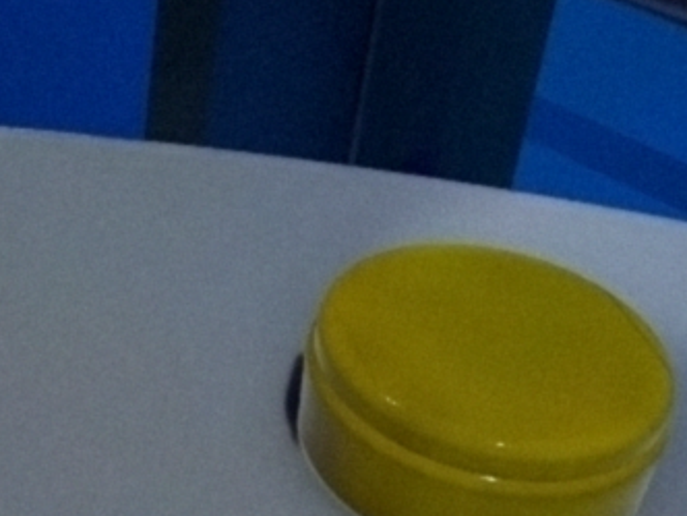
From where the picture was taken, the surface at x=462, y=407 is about 14.7cm away.
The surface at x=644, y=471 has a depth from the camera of 15.2cm.
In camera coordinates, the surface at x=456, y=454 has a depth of 14.4cm.
